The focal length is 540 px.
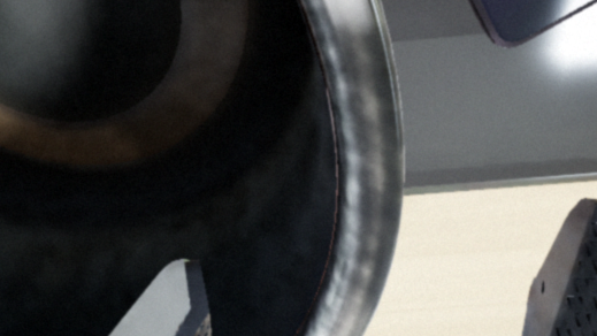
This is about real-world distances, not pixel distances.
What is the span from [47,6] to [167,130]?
6.9 centimetres

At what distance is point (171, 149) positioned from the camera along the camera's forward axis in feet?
0.83

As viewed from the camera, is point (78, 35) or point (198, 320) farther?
point (78, 35)

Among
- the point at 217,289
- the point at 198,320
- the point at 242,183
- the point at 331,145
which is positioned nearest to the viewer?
the point at 198,320

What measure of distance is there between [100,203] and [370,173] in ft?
0.66

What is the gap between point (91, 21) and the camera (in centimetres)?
21.3

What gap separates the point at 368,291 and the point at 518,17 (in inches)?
5.59

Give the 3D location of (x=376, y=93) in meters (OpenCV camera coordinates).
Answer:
(0.012, -0.012, 0.086)

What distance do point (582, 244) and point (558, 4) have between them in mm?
161

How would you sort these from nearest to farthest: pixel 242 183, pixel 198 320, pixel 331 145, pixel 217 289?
1. pixel 198 320
2. pixel 331 145
3. pixel 217 289
4. pixel 242 183

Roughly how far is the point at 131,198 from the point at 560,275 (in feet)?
0.72

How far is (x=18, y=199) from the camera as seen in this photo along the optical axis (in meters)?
0.26

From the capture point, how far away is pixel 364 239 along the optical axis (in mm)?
104

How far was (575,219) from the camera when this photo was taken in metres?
0.07

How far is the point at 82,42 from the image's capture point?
0.716ft

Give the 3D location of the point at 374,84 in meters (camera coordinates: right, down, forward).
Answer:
(0.012, -0.013, 0.085)

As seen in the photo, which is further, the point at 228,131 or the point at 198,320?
the point at 228,131

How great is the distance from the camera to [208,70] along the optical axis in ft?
0.75

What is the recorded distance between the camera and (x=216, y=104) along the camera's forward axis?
9.39 inches

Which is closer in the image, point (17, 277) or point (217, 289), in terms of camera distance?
point (217, 289)

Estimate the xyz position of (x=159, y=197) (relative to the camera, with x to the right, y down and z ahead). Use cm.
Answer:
(-6.6, 1.4, 25.9)

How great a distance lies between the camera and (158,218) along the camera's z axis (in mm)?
256
